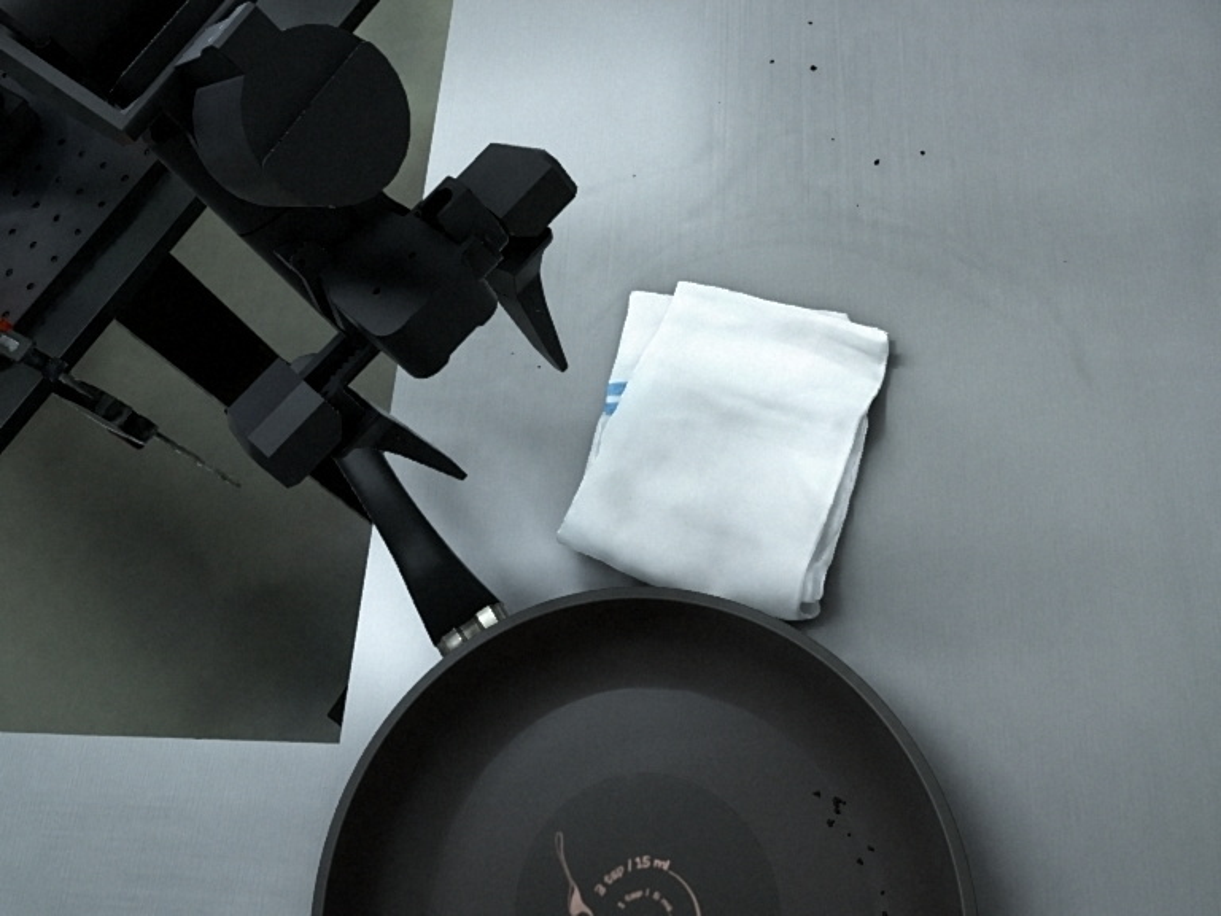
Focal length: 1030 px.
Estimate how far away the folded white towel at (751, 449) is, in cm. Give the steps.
True size ≈ 15.7 cm
Edge pixels: (604, 409), (855, 478)
Apparent size = sqrt((855 - 604)^2 + (478 - 409)^2) = 260 px
Distance = focal length * true size / apparent size = 1030 * 15.7 / 260 = 62.2 cm
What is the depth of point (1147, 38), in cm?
66.8
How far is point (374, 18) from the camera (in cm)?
216.7
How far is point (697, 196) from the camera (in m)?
0.695
